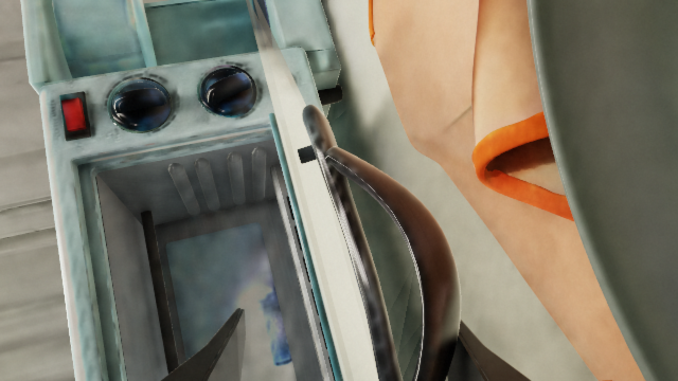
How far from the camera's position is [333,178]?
0.546ft

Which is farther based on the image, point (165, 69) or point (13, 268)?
point (13, 268)

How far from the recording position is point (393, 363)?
15.0cm

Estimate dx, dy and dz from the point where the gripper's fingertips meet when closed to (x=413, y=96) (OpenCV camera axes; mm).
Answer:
(32, -92, 33)

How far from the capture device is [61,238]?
0.280m

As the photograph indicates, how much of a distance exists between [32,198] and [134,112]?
145.8 centimetres

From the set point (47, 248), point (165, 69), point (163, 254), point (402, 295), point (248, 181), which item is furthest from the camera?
point (47, 248)

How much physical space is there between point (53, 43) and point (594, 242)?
0.361 m

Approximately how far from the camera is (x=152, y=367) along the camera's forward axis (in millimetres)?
353

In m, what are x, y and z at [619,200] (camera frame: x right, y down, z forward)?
(0.057, 0.002, 0.098)

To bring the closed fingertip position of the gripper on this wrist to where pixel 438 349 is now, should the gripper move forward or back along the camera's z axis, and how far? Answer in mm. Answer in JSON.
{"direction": "back", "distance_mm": 36}

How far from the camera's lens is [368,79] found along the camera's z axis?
32.0cm

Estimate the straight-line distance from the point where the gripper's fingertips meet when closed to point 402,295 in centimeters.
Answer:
17.7

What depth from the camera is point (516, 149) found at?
0.131 metres

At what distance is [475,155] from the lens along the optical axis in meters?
0.127

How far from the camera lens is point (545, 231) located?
0.156m

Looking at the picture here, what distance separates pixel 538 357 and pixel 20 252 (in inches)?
74.28

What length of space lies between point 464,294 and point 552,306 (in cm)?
10.0

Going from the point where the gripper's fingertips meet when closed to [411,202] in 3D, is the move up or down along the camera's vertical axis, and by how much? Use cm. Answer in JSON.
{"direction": "up", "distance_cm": 4.6}

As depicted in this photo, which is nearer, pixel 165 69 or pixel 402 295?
pixel 165 69

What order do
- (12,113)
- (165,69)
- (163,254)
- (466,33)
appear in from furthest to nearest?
(12,113) → (163,254) → (165,69) → (466,33)

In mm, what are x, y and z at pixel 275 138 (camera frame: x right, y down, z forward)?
(-22, -19, 172)

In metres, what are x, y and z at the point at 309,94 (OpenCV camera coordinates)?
(-0.020, -0.066, 0.333)

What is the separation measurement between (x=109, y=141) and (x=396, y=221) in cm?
22.0

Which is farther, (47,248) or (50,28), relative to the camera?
(47,248)

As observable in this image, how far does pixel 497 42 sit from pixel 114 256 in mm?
280

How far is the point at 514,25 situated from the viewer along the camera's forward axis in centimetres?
11.2
